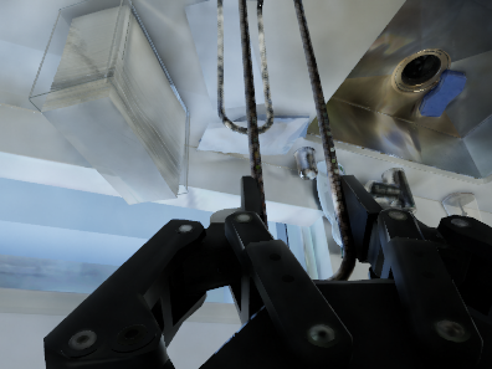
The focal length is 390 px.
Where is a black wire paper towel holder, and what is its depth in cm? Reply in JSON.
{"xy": [257, 172], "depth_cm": 16.4}
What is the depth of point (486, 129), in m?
1.03
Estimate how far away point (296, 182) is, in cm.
87.1
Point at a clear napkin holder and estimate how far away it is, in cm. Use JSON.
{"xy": [77, 44], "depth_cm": 48.1}
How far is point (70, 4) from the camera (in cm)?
53.7
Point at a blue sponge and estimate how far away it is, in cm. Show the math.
Location: (450, 78)
Edges: (426, 115), (459, 72)
Apparent size = sqrt((459 - 426)^2 + (115 - 72)^2) = 54 px
Physical size ≈ 12.5 cm
Distance from the camera = focal length * physical size / apparent size = 390 * 12.5 / 54 = 90.3 cm
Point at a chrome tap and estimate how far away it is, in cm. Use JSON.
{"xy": [399, 185], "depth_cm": 88.5}
